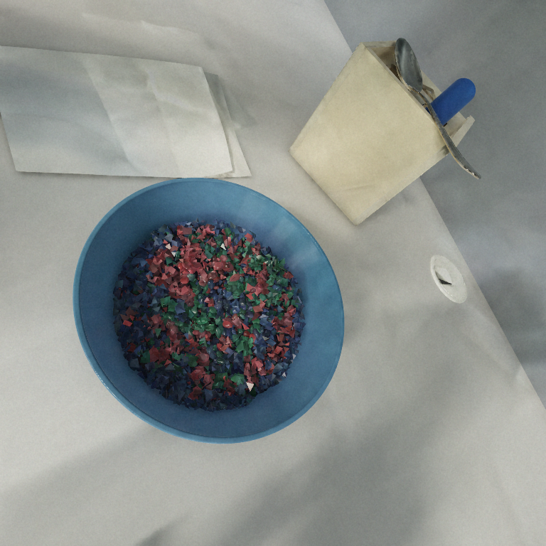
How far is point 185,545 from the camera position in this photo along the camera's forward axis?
0.167 metres

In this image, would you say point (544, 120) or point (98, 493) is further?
point (544, 120)

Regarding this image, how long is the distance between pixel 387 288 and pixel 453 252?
220 millimetres

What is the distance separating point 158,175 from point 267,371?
0.206 meters

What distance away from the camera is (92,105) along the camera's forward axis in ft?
0.863

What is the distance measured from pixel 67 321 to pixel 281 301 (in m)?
0.156

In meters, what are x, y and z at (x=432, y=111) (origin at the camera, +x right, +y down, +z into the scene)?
(0.160, -0.162, 0.276)

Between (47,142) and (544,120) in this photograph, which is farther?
(544,120)

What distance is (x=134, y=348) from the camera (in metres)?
0.170

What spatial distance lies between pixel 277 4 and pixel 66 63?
0.522 m

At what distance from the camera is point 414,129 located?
280mm

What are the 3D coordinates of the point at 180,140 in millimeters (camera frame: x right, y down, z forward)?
(-99, -142, 296)

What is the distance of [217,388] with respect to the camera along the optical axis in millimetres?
181

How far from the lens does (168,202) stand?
19.7cm

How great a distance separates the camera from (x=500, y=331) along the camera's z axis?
0.444 metres

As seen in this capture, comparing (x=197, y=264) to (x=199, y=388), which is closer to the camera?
(x=199, y=388)

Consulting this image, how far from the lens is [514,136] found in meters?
0.422
